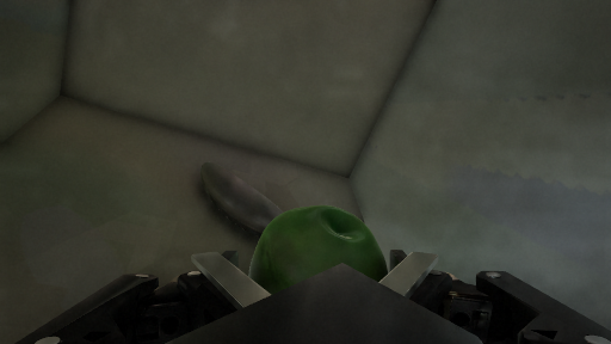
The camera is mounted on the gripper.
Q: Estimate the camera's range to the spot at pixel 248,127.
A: Maybe 13.1 in.
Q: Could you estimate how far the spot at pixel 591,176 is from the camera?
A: Around 5.8 in.
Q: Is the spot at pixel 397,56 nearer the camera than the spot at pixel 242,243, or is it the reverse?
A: The spot at pixel 242,243, it seems.
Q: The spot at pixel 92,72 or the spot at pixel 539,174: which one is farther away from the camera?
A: It would be the spot at pixel 92,72.
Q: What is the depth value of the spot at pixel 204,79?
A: Approximately 12.2 in.
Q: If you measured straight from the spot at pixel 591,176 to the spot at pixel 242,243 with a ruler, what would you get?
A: About 6.8 in, straight-line.
